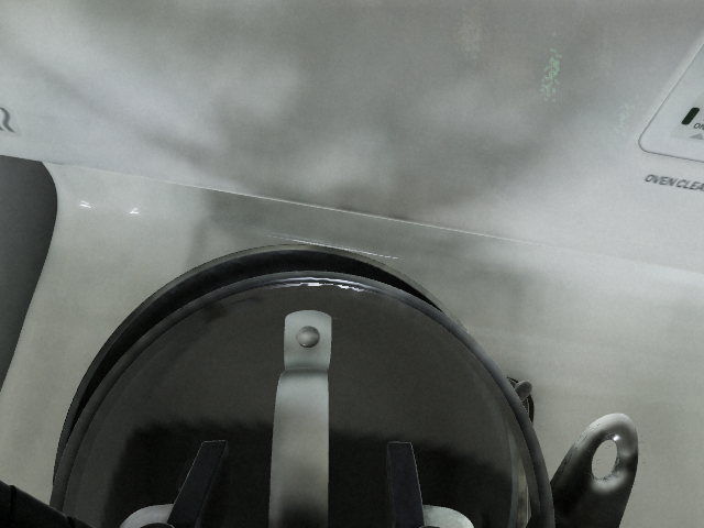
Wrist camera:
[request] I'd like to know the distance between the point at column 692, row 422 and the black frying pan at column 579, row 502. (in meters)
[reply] 0.172 m
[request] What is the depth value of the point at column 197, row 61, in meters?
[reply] 0.176 m
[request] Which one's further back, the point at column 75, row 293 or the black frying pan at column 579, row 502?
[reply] The point at column 75, row 293
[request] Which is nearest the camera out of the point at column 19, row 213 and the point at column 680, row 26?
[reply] The point at column 680, row 26
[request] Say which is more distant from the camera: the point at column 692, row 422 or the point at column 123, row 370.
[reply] The point at column 692, row 422
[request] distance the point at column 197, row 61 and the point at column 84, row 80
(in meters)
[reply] 0.041 m
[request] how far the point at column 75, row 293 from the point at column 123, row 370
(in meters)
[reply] 0.140 m
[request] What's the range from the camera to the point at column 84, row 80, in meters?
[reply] 0.186 m
